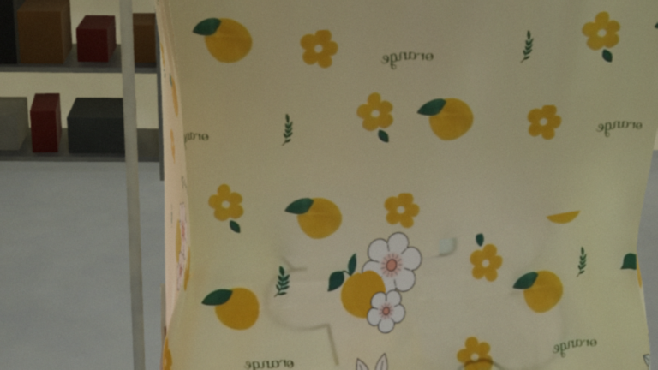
distance from camera to the surface at (139, 250), in m? Leave out the unit. -> 2.33
The surface at (134, 116) — depth, in m? Leave out the unit. -> 2.23
Please give distance of the surface at (134, 289) from the surface at (128, 39). (in m) Leave out the unit. -> 0.48
please estimate depth for the surface at (139, 253)
(in m) Leave out the unit. -> 2.33
